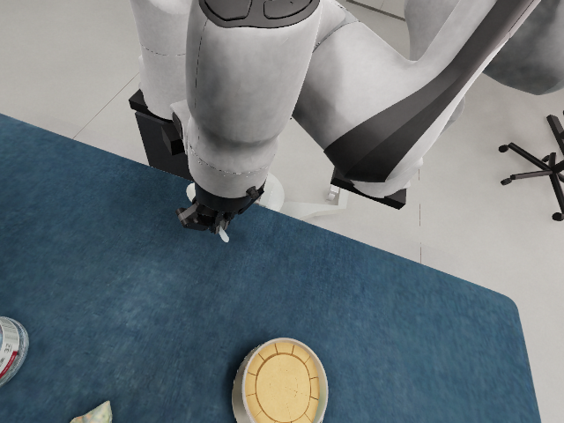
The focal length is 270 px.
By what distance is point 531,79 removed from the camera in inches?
14.36

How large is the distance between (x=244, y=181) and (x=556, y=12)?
385 mm

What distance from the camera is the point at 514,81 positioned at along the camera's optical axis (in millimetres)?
380

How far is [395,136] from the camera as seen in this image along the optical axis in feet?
0.650

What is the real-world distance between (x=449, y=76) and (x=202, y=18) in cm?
15.7

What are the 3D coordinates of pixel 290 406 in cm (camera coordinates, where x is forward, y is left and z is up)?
(36.4, -1.0, -25.8)

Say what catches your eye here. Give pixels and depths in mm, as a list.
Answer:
- bowl (318, 412): 366 mm

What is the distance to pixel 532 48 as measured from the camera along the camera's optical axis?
0.341 metres

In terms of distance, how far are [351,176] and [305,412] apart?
12.66 inches

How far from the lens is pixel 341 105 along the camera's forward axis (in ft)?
0.693

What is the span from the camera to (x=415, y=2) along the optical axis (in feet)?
1.282

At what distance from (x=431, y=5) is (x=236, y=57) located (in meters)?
0.370

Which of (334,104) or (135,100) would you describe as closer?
(334,104)

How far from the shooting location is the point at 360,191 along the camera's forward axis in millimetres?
623

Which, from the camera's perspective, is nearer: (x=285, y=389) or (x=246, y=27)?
(x=246, y=27)

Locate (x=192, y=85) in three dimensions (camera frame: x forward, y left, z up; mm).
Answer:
(183, 62, 87)

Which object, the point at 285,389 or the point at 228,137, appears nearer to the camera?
the point at 228,137

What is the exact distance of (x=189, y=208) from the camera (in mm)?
343
